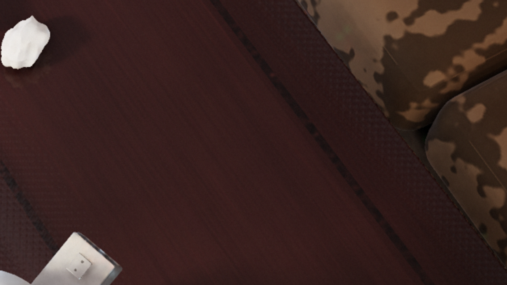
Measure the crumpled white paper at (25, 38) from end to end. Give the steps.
Real size ≈ 5.7 cm
Endpoints: (7, 66), (37, 21)
Size in the image = sqrt((37 - 7)^2 + (66 - 21)^2) = 54 px
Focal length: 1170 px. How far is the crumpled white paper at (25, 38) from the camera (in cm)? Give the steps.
Depth = focal length * real size / size in the image = 1170 * 5.7 / 54 = 123.5 cm
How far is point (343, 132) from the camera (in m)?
1.250
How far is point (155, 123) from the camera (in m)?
1.253
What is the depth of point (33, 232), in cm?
121.0
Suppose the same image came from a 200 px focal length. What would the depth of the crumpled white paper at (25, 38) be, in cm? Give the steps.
Depth = focal length * real size / size in the image = 200 * 5.7 / 54 = 21.1 cm
